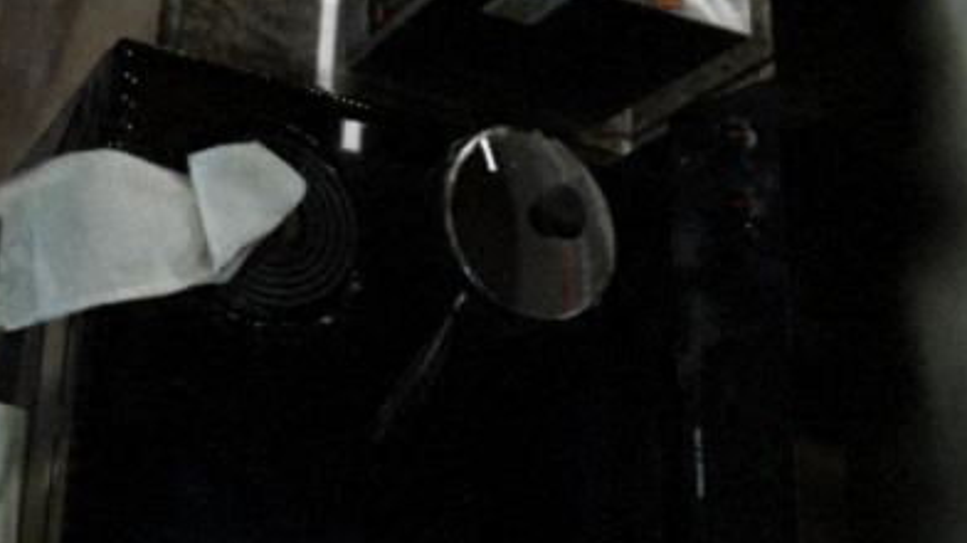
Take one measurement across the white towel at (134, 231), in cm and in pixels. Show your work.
Physical size ≈ 14.5 cm
Opposite edges: (116, 150), (150, 298)
Size in pixels = √((150 − 116)² + (298 − 150)²) = 152 px
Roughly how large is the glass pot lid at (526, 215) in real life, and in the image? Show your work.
Physical size ≈ 20.4 cm
Opposite edges: (485, 133), (577, 317)
Size in pixels = √((577 − 485)² + (317 − 133)²) = 206 px
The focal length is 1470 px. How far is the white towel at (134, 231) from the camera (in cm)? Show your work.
Distance from the camera = focal length × physical size / size in pixels = 1470 × 14.5 / 152 = 140.2 cm
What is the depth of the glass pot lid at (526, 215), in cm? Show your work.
Distance from the camera = focal length × physical size / size in pixels = 1470 × 20.4 / 206 = 145.6 cm
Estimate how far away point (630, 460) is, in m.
1.501
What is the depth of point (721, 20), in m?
1.494
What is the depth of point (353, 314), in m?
1.456
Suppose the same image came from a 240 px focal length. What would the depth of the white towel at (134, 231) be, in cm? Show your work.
Distance from the camera = focal length × physical size / size in pixels = 240 × 14.5 / 152 = 22.9 cm
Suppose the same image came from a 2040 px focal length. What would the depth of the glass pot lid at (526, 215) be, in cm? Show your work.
Distance from the camera = focal length × physical size / size in pixels = 2040 × 20.4 / 206 = 202.0 cm
